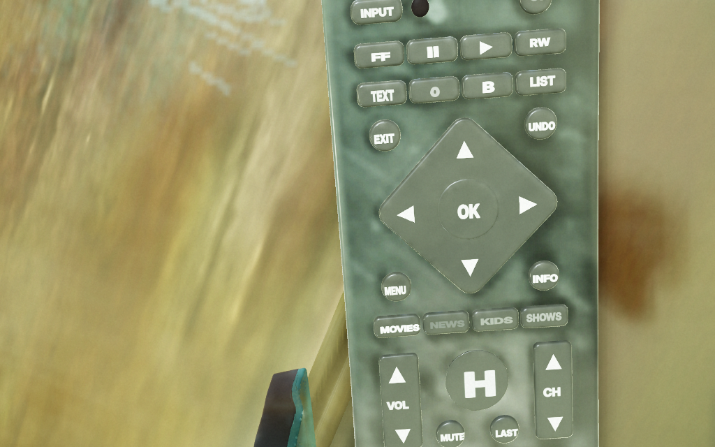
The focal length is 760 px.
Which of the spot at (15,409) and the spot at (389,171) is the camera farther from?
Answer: The spot at (15,409)
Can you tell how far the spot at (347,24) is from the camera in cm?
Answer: 14.9 centimeters
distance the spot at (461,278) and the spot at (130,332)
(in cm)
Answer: 13.7 centimeters
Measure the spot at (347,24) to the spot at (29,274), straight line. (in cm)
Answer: 21.1 centimeters
